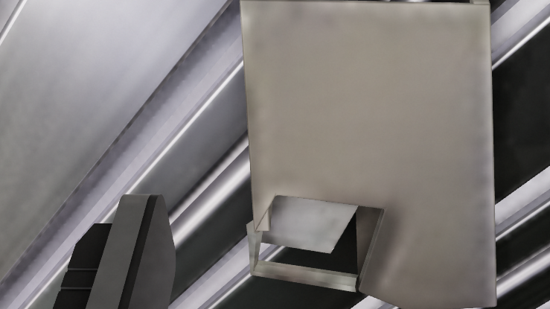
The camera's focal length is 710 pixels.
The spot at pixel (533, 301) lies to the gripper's right.
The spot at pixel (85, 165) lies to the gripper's left.
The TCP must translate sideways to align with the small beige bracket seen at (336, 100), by 0.6 centimeters left.
